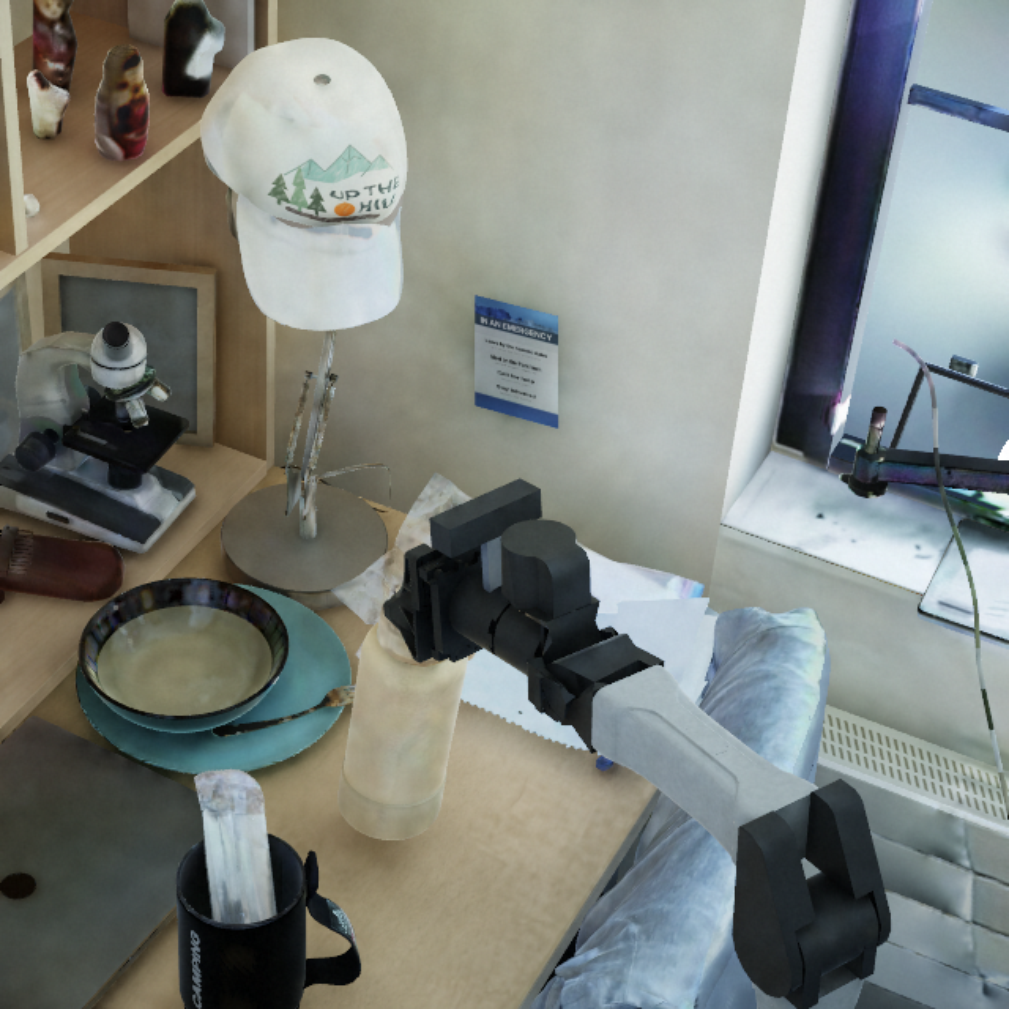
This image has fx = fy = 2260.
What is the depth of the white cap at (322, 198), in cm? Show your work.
Actual span ≈ 25.2 cm
Opposite edges: (271, 45), (364, 322)
Apparent span = √((364 - 271)² + (322 - 45)²) = 292 px
Distance from the camera = focal length · actual span / apparent span = 2260 · 25.2 / 292 = 195.0 cm
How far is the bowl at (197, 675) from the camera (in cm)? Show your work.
Actual span ≈ 19.8 cm
Opposite edges: (80, 667), (288, 641)
Apparent span = √((288 - 80)² + (667 - 641)²) = 210 px
Distance from the camera = focal length · actual span / apparent span = 2260 · 19.8 / 210 = 213.1 cm
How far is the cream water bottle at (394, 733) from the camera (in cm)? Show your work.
Actual span ≈ 8.9 cm
Opposite edges: (350, 725), (450, 744)
Apparent span = √((450 - 350)² + (744 - 725)²) = 102 px
Distance from the camera = focal length · actual span / apparent span = 2260 · 8.9 / 102 = 197.2 cm
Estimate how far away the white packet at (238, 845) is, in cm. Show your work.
Actual span ≈ 5.0 cm
Opposite edges: (205, 850), (267, 842)
Apparent span = √((267 - 205)² + (850 - 842)²) = 63 px
Distance from the camera = focal length · actual span / apparent span = 2260 · 5.0 / 63 = 179.4 cm
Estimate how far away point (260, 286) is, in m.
1.986
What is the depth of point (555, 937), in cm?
199.0
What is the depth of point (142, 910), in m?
1.955
